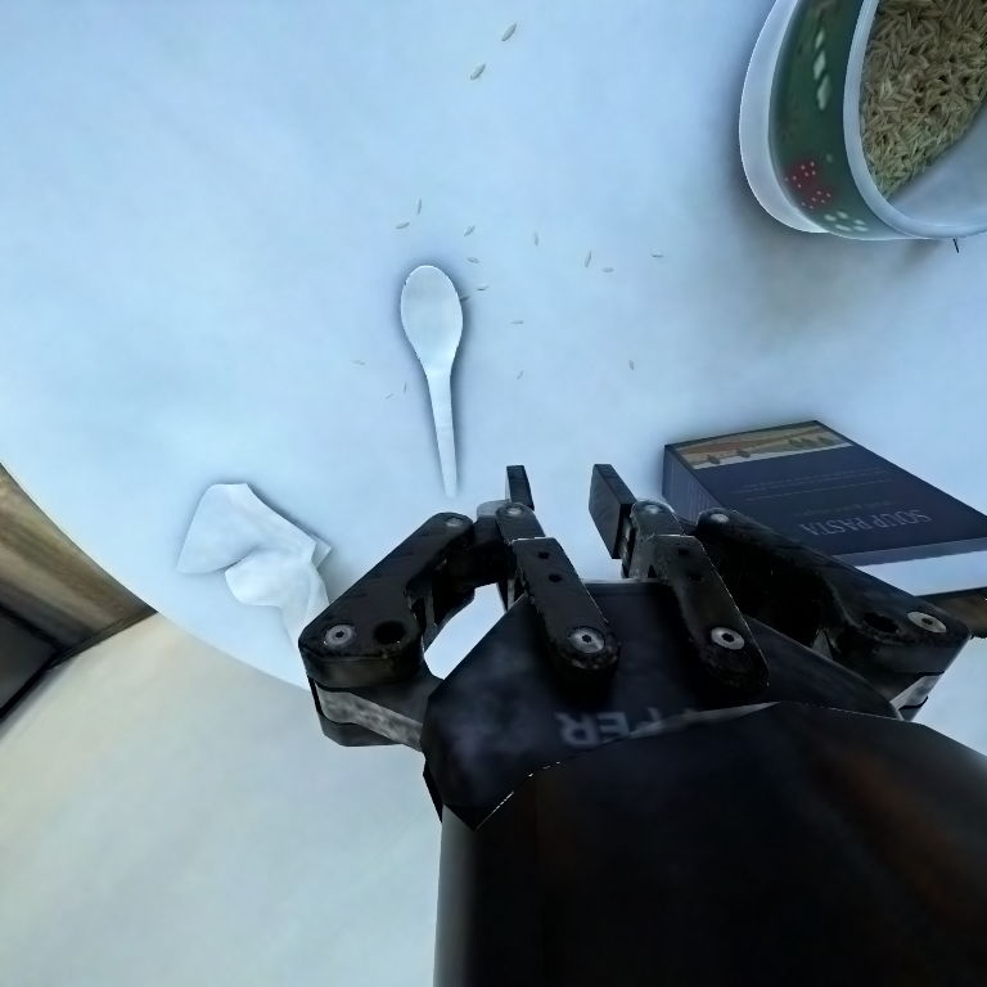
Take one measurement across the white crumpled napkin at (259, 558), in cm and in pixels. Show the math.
True size ≈ 6.8 cm
Edges: (235, 596), (286, 519)
Apparent size = √((286 − 235)² + (596 − 519)²) = 92 px
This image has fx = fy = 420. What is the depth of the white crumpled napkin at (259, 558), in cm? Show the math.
Depth = focal length × true size ÷ apparent size = 420 × 6.8 ÷ 92 = 31.0 cm
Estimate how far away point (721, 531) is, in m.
0.120
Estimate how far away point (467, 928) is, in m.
0.043
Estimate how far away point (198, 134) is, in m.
0.199
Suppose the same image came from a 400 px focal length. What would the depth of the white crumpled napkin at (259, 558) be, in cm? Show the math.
Depth = focal length × true size ÷ apparent size = 400 × 6.8 ÷ 92 = 29.6 cm
